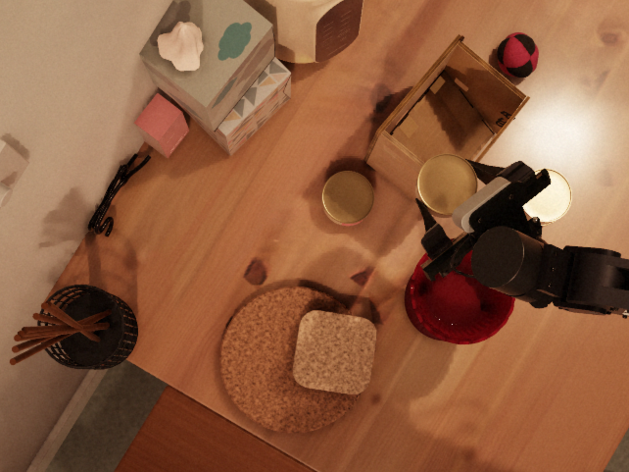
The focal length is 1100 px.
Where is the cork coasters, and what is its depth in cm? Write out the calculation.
Location: (329, 336)
Opposite edges: (295, 346), (373, 358)
Span in pixels = √((373 - 295)² + (358 - 346)²) = 79 px
True span ≈ 9.9 cm
Depth = focal length × true span / span in pixels = 1100 × 9.9 / 79 = 137.8 cm
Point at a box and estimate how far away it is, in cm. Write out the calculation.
Location: (475, 96)
Opposite edges: (407, 93), (482, 157)
Span in pixels = √((482 - 407)² + (157 - 93)²) = 99 px
True span ≈ 11.5 cm
Depth = focal length × true span / span in pixels = 1100 × 11.5 / 99 = 127.8 cm
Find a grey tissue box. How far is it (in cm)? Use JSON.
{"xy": [206, 26], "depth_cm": 118.8}
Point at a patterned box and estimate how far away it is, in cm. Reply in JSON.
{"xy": [254, 110], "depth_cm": 132.4}
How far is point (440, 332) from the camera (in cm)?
134.7
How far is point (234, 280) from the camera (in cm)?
143.6
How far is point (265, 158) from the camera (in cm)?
144.0
